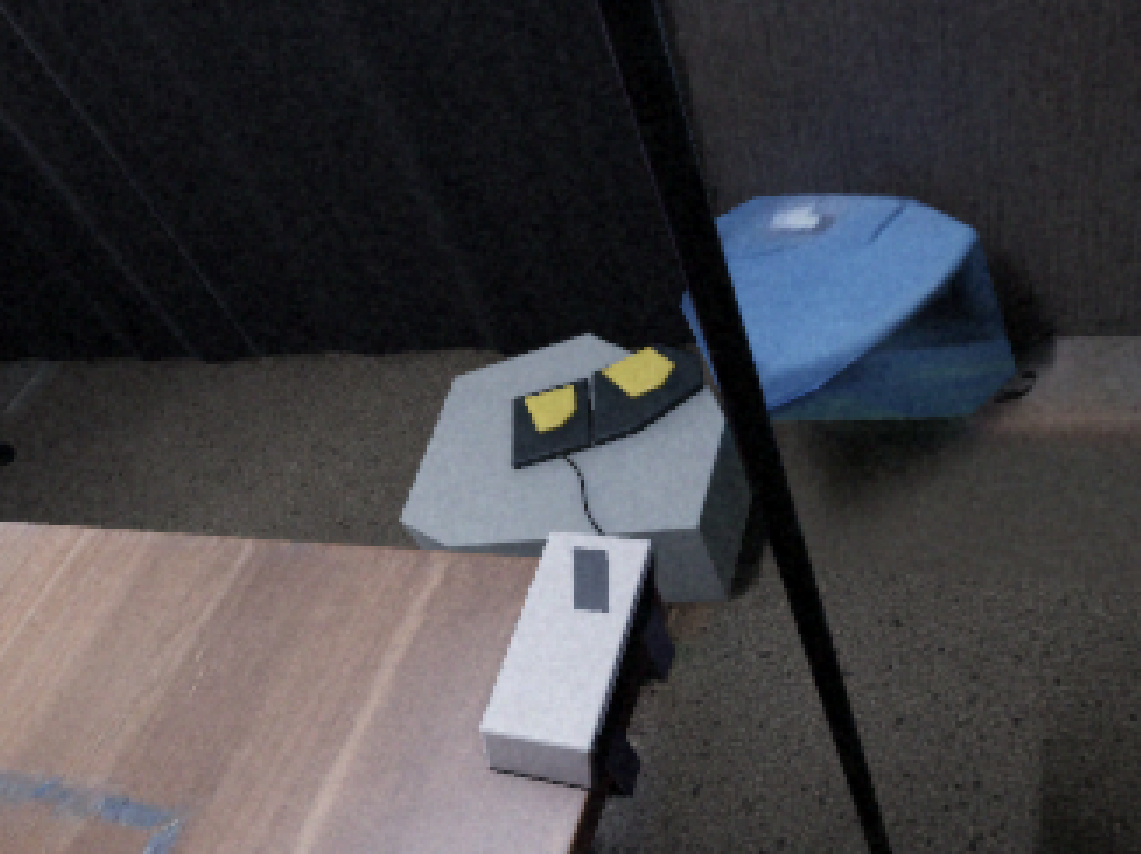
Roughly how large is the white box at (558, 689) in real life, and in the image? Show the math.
Real size ≈ 15.0 cm
Edges: (533, 779), (603, 535)
Size in the image = √((603 − 533)² + (779 − 535)²) = 254 px
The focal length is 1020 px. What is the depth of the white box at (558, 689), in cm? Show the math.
Depth = focal length × real size ÷ size in the image = 1020 × 15.0 ÷ 254 = 60.2 cm
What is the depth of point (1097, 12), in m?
1.380
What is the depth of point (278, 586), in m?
0.735
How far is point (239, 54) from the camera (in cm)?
178.5
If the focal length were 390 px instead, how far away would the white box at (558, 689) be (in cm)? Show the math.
Depth = focal length × real size ÷ size in the image = 390 × 15.0 ÷ 254 = 23.0 cm
